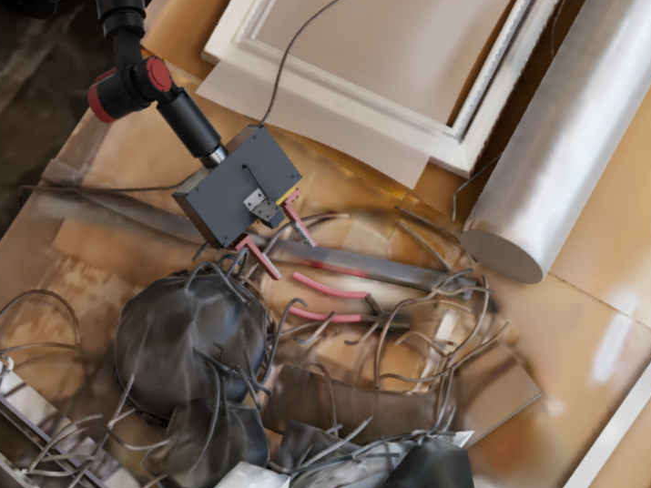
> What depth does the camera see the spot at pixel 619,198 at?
4.56 m from the camera.
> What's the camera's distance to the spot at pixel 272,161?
Its depth is about 4.40 m.
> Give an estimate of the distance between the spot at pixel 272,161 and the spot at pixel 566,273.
Roughly 0.42 m in a straight line.
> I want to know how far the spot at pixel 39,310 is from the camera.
Around 4.49 m.
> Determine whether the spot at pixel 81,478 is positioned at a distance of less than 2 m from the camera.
no
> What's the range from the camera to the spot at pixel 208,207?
I'd say 4.37 m.
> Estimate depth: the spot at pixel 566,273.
Around 4.52 m.
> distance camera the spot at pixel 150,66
Close to 4.33 m.
